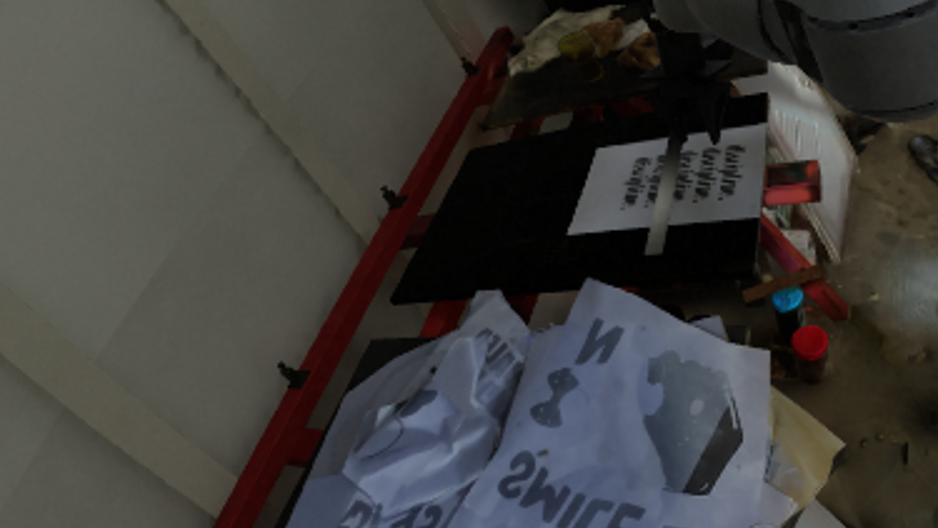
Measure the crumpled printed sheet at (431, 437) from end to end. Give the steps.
True size ~ 18.7 cm
Endpoints: (353, 482), (482, 409)
Apparent size = sqrt((482 - 353)**2 + (482 - 409)**2) = 148 px
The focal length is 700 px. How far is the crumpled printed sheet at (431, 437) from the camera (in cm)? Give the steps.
Distance = focal length * true size / apparent size = 700 * 18.7 / 148 = 88.4 cm
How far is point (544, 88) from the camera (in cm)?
135.6
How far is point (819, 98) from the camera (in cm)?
172.8
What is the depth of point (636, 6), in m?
1.381
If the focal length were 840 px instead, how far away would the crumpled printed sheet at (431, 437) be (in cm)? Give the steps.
Distance = focal length * true size / apparent size = 840 * 18.7 / 148 = 106.1 cm
